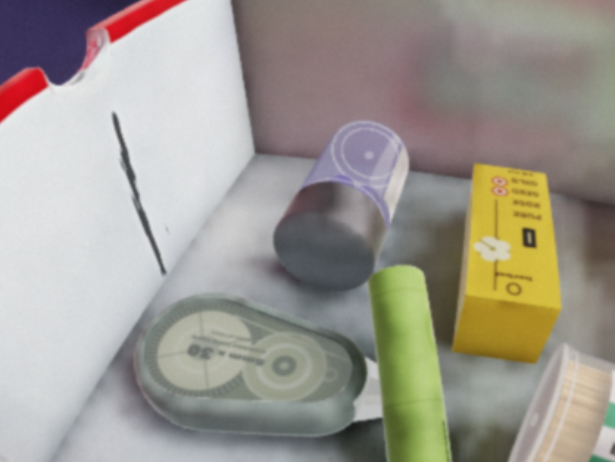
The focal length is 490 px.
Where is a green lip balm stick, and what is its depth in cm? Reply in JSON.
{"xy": [411, 402], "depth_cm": 11.8}
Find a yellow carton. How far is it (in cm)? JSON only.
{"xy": [520, 315], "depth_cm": 13.8}
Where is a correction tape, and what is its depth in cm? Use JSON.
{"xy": [192, 346], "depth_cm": 15.1}
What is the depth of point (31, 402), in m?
0.13
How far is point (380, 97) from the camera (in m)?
0.22
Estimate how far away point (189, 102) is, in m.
0.19
